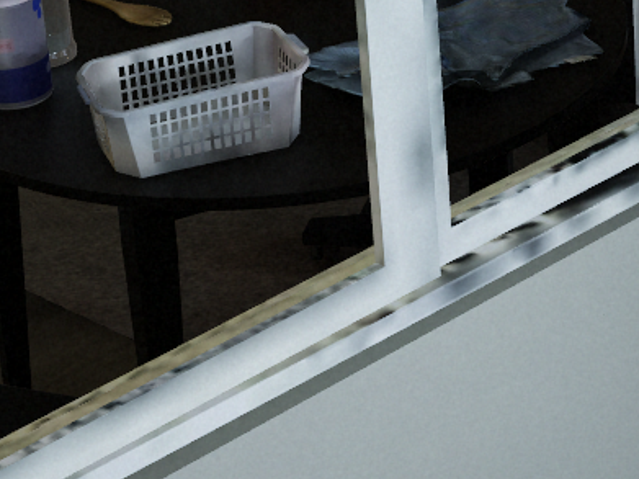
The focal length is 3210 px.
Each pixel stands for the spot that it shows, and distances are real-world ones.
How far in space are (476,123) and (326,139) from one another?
0.676 feet

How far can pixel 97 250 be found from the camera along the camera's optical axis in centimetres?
576.8

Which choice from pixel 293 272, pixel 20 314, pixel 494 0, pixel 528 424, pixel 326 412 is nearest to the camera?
pixel 326 412

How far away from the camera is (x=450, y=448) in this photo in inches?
146.94

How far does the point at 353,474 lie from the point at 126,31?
1290 mm

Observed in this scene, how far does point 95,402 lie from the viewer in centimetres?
350.8

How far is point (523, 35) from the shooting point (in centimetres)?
458.6

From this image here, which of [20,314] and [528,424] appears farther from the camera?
[20,314]

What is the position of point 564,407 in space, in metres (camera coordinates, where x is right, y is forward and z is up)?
(0.295, 3.863, -0.203)

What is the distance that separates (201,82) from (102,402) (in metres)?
1.123

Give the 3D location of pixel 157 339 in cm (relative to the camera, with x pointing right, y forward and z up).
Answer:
(-22.1, 438.2, -13.6)

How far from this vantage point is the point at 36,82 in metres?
4.513

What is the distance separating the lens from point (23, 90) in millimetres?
4506

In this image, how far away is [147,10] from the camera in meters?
4.784

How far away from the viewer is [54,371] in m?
5.388

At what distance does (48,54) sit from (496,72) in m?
0.634

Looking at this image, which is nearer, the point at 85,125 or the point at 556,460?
the point at 556,460

